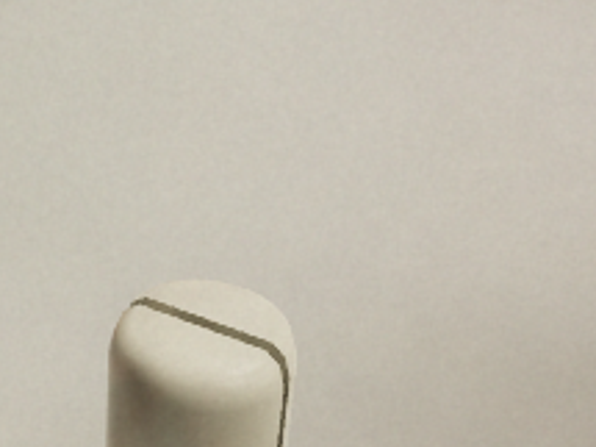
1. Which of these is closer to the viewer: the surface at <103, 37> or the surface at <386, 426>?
surface at <386, 426>
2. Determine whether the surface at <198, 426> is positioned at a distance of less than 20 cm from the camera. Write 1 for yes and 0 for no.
1
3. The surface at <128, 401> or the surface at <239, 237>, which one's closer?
surface at <128, 401>
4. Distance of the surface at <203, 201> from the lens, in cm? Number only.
25.7
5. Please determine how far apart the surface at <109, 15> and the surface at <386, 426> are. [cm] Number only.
11.1
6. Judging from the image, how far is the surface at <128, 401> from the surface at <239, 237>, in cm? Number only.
11.2
